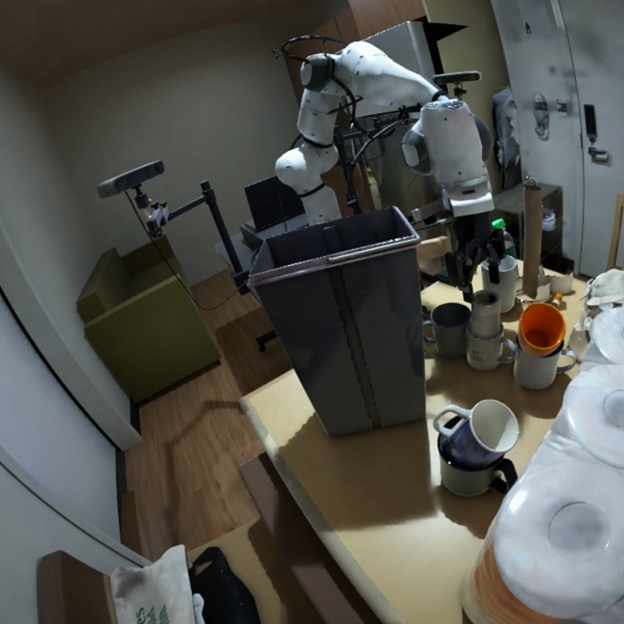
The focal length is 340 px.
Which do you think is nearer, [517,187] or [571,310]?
[571,310]

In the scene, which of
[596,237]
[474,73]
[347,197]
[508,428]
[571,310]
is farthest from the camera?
[596,237]

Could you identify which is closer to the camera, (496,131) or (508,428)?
(508,428)

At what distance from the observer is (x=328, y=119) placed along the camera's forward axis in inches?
33.91

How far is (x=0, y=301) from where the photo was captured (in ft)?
3.885

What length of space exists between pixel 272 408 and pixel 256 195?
1031mm

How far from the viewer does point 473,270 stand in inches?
20.87

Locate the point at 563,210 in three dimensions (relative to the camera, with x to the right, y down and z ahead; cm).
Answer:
(170.1, -67.7, 178.2)

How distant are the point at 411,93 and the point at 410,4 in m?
1.545

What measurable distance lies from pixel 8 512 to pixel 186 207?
1127 millimetres

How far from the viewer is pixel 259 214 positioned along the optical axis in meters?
1.499

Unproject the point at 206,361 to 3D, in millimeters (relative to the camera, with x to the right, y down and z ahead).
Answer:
(-708, 332, 2197)

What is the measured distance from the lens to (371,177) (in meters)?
2.213

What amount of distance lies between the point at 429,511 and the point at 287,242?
47.8 centimetres

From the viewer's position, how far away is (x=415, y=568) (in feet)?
1.190

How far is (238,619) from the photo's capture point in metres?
0.523

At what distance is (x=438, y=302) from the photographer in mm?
864
